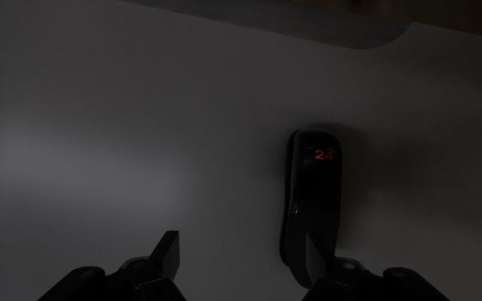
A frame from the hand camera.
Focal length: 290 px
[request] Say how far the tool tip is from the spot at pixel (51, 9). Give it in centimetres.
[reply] Roughly 27.2cm.
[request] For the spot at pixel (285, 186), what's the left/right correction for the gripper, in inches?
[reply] Close to 1.6in to the right.
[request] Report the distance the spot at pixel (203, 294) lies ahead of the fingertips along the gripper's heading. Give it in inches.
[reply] Looks like 4.3in.
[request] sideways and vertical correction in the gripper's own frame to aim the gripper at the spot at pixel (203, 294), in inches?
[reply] It's 1.5in to the left and 4.0in down in the gripper's frame.
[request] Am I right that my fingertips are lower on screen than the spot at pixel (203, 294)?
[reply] No.
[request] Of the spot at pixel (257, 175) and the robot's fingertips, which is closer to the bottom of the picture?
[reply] The robot's fingertips are nearer the bottom of the picture than the spot at pixel (257, 175).
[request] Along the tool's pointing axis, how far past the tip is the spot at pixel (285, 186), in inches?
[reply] 3.8in.
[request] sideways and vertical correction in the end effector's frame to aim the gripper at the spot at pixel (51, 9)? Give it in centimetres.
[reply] In the end effector's frame, pointing the fingers straight at the spot at pixel (51, 9) calls for a shift of 17.6cm to the left and 17.4cm up.
